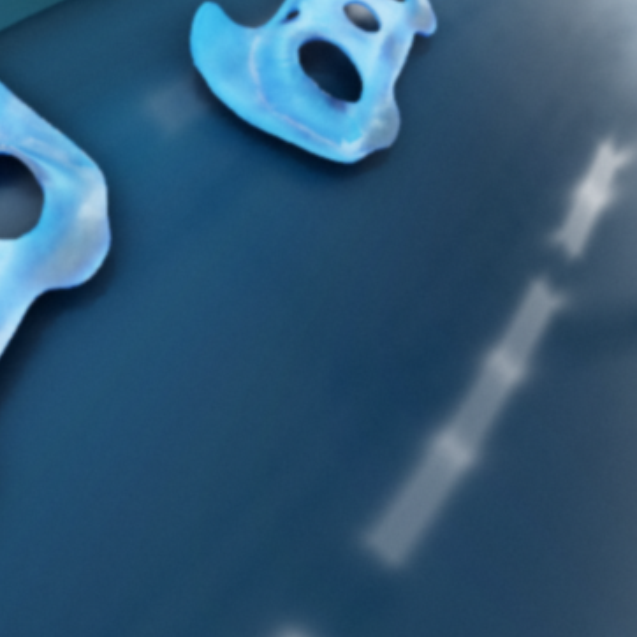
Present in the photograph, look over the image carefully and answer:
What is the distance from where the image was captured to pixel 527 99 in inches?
12.27

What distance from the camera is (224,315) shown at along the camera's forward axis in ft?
0.623

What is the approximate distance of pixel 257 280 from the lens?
199 millimetres

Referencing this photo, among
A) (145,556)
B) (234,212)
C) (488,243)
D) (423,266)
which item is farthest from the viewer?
(488,243)

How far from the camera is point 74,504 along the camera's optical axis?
0.154 m

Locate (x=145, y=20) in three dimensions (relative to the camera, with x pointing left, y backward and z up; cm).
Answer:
(6.6, -19.7, 11.5)

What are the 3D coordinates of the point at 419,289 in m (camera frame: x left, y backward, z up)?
(-0.041, -0.235, 0.011)

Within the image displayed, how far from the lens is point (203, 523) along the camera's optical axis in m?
0.172

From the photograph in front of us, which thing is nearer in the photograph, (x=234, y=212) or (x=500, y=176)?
(x=234, y=212)

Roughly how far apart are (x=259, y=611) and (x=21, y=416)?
9.7 centimetres

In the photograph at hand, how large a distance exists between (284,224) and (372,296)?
4.4cm

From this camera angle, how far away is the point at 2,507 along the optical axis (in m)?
0.143

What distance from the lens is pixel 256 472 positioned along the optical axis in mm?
184

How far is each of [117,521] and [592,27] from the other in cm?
47.3

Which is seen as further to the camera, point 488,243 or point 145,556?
point 488,243

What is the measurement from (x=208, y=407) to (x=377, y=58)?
0.154 metres

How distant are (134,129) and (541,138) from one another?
232 millimetres

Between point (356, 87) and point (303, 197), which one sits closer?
point (303, 197)

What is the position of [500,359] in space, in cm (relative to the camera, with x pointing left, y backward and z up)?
(-8.1, -25.0, -2.0)

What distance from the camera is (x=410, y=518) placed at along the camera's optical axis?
210 mm

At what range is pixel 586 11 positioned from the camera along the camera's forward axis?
403 millimetres

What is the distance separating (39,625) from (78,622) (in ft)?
0.038

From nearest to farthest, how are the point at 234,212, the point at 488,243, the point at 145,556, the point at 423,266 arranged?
the point at 145,556
the point at 234,212
the point at 423,266
the point at 488,243
